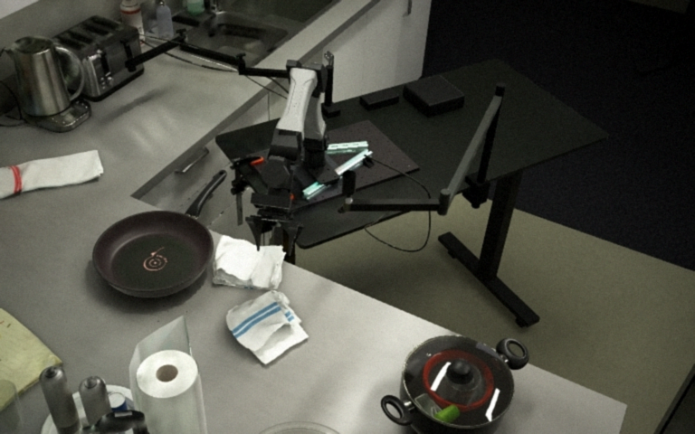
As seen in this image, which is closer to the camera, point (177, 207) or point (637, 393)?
point (177, 207)

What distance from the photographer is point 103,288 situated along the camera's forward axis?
1939mm

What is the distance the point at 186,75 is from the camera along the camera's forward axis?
109.18 inches

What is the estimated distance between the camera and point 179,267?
2004 mm

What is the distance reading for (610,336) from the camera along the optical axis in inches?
123.18

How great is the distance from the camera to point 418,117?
2574mm

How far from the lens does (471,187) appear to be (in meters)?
2.287

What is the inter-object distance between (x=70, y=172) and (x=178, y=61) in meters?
0.752

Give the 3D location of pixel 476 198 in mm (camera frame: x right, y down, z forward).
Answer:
(395, -57, 2283)

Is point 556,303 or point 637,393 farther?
point 556,303

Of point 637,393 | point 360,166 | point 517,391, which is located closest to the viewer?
point 517,391

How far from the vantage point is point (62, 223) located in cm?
212.1

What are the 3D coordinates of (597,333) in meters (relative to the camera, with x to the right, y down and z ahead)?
(1.054, 0.490, 3.141)

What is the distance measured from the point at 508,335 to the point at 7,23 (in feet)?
7.241

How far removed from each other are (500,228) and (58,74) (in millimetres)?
1750

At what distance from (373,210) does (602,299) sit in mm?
1988

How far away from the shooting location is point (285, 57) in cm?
291.5
